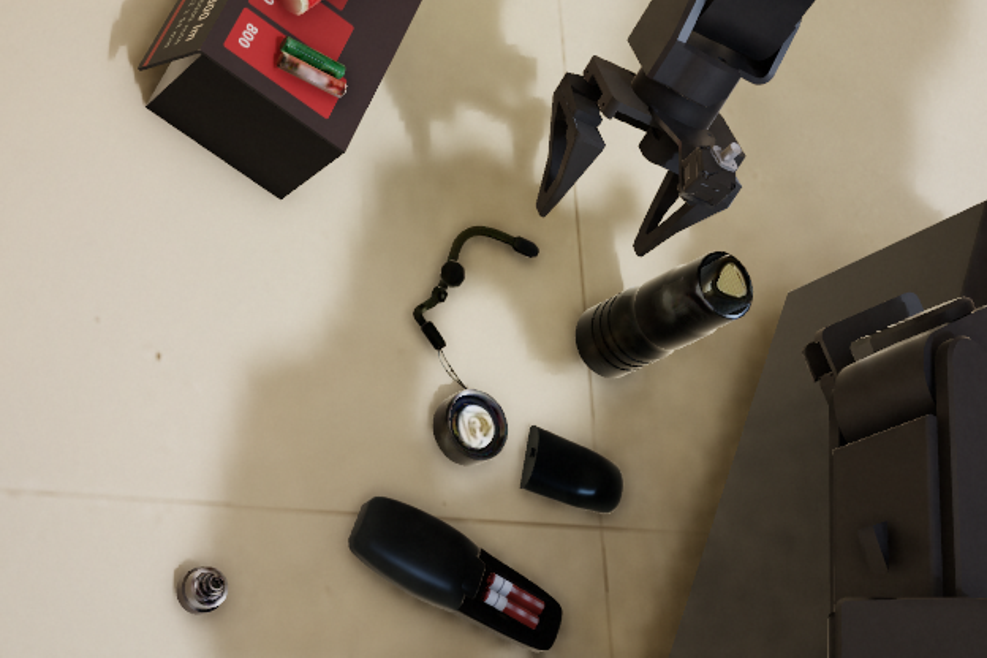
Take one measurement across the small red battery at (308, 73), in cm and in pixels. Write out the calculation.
Physical span ≈ 4.6 cm
Endpoints: (278, 58), (344, 91)
Span in pixels = sqrt((344 - 278)^2 + (91 - 58)^2) = 74 px
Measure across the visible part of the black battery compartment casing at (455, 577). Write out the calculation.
Physical span ≈ 4.8 cm
Endpoints: (440, 608), (473, 542)
Span in pixels = sqrt((473 - 440)^2 + (608 - 542)^2) = 74 px
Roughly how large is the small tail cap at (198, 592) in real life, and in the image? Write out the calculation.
Physical span ≈ 3.0 cm
Endpoints: (183, 608), (220, 571)
Span in pixels = sqrt((220 - 183)^2 + (608 - 571)^2) = 52 px
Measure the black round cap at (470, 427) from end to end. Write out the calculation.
Physical span ≈ 5.1 cm
Endpoints: (437, 444), (503, 411)
Span in pixels = sqrt((503 - 437)^2 + (444 - 411)^2) = 74 px
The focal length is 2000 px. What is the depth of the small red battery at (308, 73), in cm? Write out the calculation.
Depth = focal length * physical span / span in pixels = 2000 * 4.6 / 74 = 124.3 cm
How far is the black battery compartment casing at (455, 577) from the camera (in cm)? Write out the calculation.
Depth = focal length * physical span / span in pixels = 2000 * 4.8 / 74 = 129.7 cm
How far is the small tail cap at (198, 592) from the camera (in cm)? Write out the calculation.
Depth = focal length * physical span / span in pixels = 2000 * 3.0 / 52 = 115.4 cm
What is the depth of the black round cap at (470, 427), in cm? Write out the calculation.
Depth = focal length * physical span / span in pixels = 2000 * 5.1 / 74 = 137.8 cm
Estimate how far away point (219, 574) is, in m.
1.190
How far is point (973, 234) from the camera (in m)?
1.321
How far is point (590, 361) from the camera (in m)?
1.413
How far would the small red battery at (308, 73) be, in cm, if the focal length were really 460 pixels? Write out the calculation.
Depth = focal length * physical span / span in pixels = 460 * 4.6 / 74 = 28.6 cm
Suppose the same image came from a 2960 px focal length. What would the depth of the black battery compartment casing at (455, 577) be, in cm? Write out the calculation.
Depth = focal length * physical span / span in pixels = 2960 * 4.8 / 74 = 192.0 cm
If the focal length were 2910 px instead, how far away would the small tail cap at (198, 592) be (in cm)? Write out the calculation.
Depth = focal length * physical span / span in pixels = 2910 * 3.0 / 52 = 167.9 cm
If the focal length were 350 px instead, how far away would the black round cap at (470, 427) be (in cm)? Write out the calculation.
Depth = focal length * physical span / span in pixels = 350 * 5.1 / 74 = 24.1 cm
